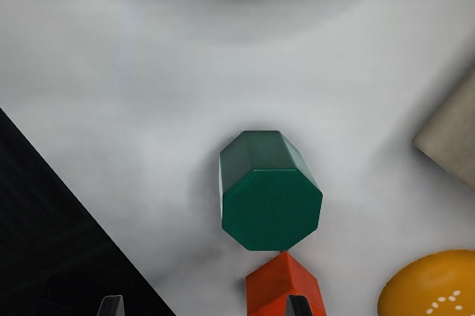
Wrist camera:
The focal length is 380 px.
Is the width of the green octagonal block seen at (279, 211) above 2cm? Return a boolean.
=> True
Guess how far the green octagonal block seen at (279, 211) is from the lens. No need to be exact.
=> 14cm.
